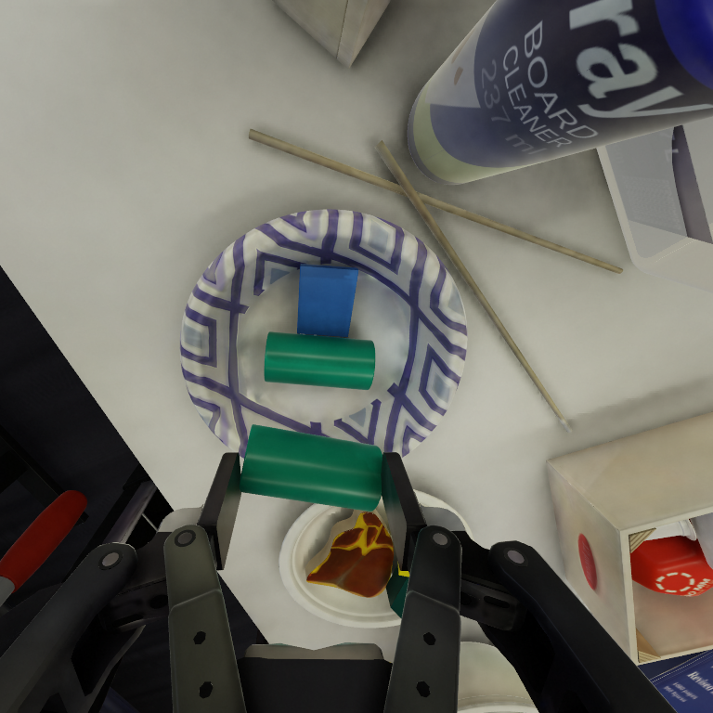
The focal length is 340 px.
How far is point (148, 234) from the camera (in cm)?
18.8
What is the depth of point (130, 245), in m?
0.190
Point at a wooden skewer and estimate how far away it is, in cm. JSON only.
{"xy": [457, 262], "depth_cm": 18.6}
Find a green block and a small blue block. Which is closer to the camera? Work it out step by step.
Green block: pixel (352, 483), depth: about 14.2 cm
Small blue block: pixel (331, 300), depth: about 18.0 cm
Compare the depths: 14.2 < 18.0
Closer to the camera: green block
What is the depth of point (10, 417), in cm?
108.8
